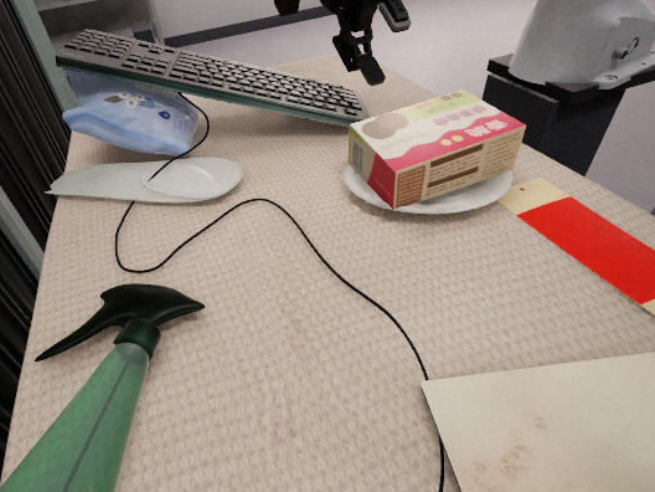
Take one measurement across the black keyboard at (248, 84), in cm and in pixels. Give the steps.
True size ~ 42.6 cm
Endpoints: (63, 46), (365, 108)
Size in the image = sqrt((365 - 63)**2 + (108 - 46)**2) = 308 px
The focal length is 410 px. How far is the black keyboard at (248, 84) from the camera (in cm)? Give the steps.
Depth = focal length * true size / size in the image = 410 * 42.6 / 308 = 56.7 cm
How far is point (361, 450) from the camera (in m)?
0.276
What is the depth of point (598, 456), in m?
0.250
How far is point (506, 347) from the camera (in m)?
0.321
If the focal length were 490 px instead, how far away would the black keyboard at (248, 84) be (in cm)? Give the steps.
Depth = focal length * true size / size in the image = 490 * 42.6 / 308 = 67.8 cm
